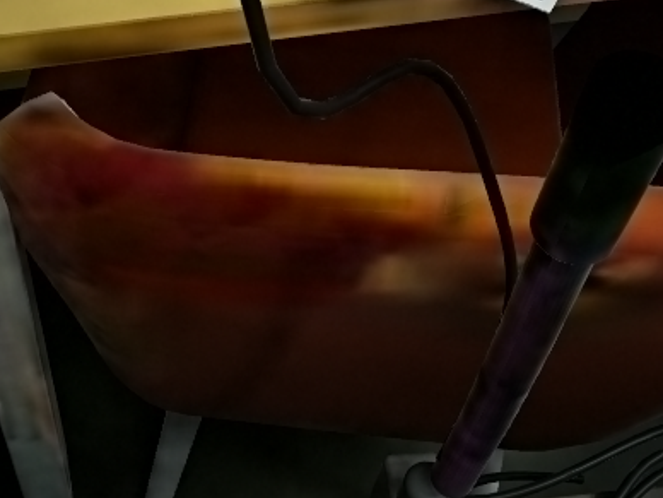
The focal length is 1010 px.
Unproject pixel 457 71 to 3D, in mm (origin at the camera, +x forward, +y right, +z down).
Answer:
(1080, 130, -185)

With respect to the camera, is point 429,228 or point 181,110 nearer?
point 429,228

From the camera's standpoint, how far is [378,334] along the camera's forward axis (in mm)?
635

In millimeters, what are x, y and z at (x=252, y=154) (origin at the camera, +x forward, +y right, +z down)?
(981, -78, -91)

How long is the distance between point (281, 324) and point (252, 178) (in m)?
0.155

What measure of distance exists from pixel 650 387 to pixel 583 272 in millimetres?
458

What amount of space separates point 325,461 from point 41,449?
1.254 ft

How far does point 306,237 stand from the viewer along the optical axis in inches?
20.15

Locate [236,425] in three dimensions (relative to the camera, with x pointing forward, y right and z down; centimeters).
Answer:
(125.8, -12.0, 22.3)

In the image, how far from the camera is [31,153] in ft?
1.668

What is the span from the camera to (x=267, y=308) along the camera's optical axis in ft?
1.991

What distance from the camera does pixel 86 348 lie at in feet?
4.254

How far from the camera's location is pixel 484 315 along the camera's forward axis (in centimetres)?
59.7

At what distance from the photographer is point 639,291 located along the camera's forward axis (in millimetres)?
555

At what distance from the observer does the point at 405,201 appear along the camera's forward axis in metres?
0.498

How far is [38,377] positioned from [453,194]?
524 mm

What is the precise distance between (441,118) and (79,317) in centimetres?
47.0

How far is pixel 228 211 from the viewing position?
1.635 ft

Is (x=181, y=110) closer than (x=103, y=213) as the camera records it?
No

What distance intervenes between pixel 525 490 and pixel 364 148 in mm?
614
